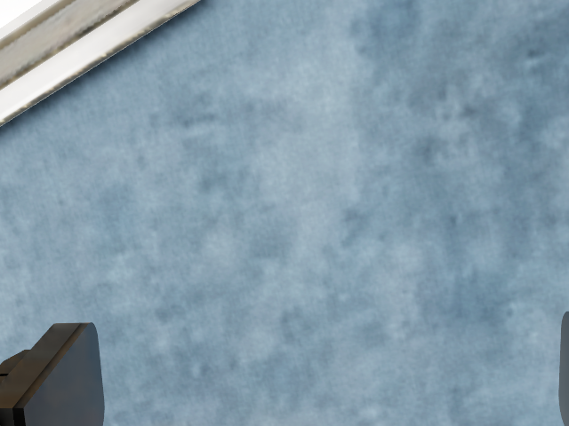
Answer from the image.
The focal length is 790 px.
* **range to point (224, 4):** 23.4 cm.
* **point (532, 197) camera depth:** 23.0 cm.
* **point (220, 419) z distance from camera:** 26.7 cm.
* **camera-to-point (443, 385) distance:** 24.9 cm.
* **point (393, 117) depth value:** 23.2 cm.
